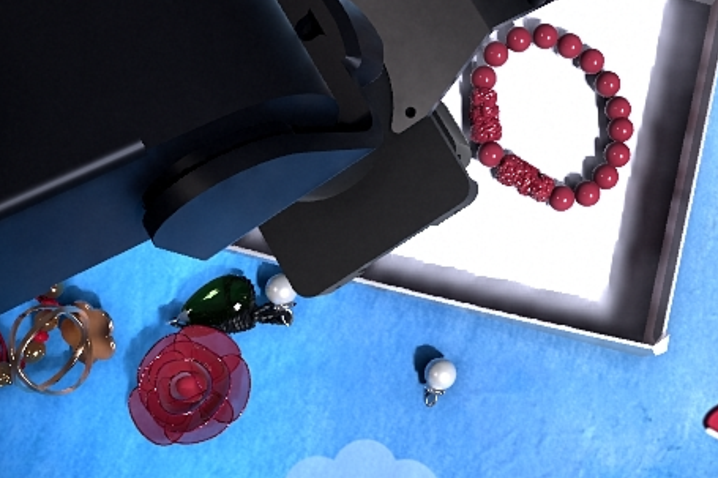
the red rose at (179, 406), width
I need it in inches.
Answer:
That'd be about 2.0 inches.
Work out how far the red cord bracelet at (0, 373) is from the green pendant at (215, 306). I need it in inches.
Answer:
Estimated: 3.4 inches.
